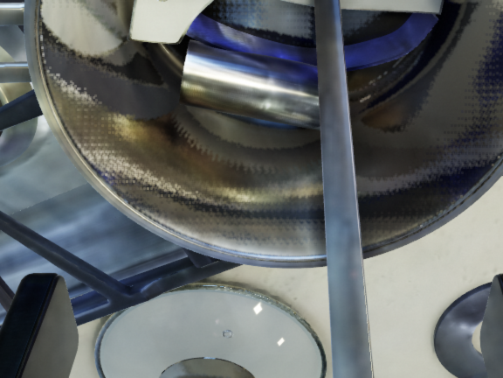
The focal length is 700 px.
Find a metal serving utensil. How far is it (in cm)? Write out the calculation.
Location: (342, 329)
Edge pixels: (323, 190), (356, 187)
Size in pixels = √((356 − 323)² + (190 − 187)²) = 33 px
Actual size ≈ 1.4 cm
Depth = focal length × actual size ÷ size in pixels = 700 × 1.4 ÷ 33 = 29.7 cm
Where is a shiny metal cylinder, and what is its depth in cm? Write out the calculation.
Location: (268, 98)
Edge pixels: (248, 117), (260, 54)
Size in pixels = √((260 − 248)² + (117 − 54)²) = 64 px
Actual size ≈ 2.9 cm
Depth = focal length × actual size ÷ size in pixels = 700 × 2.9 ÷ 64 = 31.7 cm
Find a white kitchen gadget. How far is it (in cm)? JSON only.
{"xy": [146, 15], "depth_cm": 30.6}
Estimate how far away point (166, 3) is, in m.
0.30
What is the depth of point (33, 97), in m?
0.35
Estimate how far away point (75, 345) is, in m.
0.15
